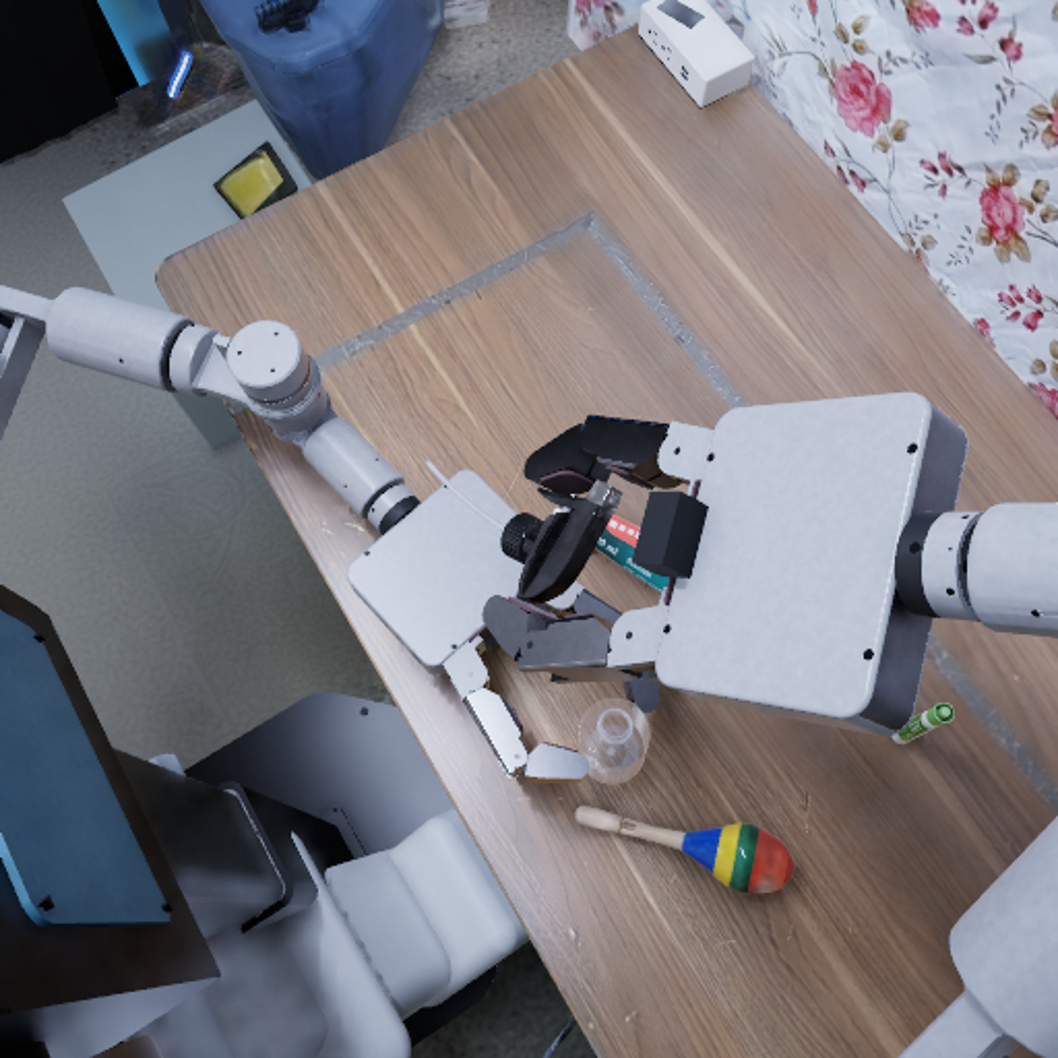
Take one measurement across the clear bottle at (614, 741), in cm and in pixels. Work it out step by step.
Physical span ≈ 5.7 cm
Edge pixels: (578, 741), (648, 741)
Apparent span = 648 − 578 = 70 px
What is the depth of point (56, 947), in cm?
46.7
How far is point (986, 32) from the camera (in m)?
0.946
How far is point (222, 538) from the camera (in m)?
2.013
